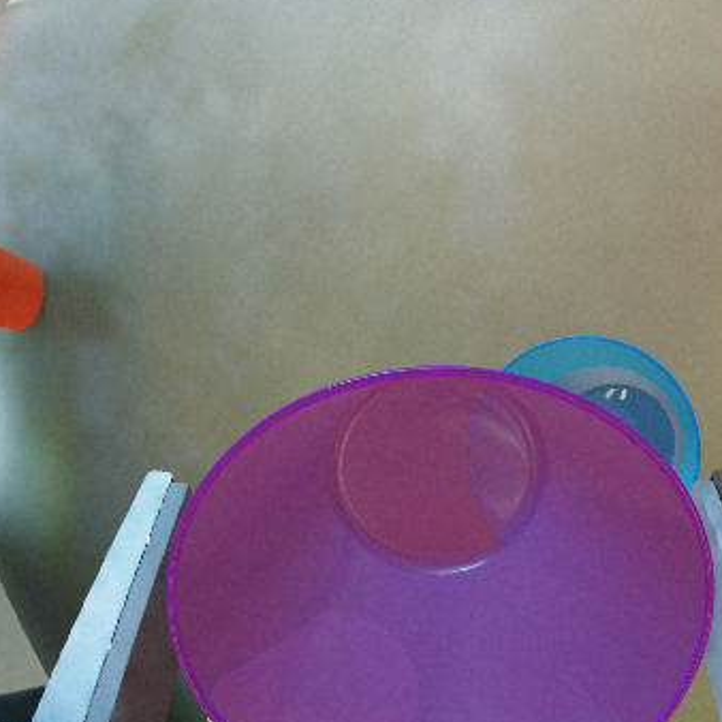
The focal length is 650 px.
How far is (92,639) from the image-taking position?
0.257ft

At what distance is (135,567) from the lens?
0.290ft

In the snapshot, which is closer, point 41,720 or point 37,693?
point 41,720

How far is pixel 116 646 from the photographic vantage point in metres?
0.078

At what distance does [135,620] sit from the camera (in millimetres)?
82

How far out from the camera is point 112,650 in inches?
3.07

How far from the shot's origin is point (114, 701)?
0.072m

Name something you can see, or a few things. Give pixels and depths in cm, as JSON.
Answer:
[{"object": "purple plastic cup", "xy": [389, 654], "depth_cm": 13.5}]

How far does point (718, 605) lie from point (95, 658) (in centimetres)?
8.6

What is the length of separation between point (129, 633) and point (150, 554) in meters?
0.014

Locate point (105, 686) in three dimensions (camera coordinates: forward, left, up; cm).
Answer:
(7.3, 3.3, -4.2)

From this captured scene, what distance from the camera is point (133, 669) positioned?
0.078m

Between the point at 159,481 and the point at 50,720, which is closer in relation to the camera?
the point at 50,720

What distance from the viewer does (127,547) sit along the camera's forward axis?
91mm

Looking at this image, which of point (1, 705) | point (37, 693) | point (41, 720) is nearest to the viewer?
point (41, 720)

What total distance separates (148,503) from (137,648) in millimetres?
25

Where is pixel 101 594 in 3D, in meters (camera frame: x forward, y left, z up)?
(0.084, 0.037, -0.034)
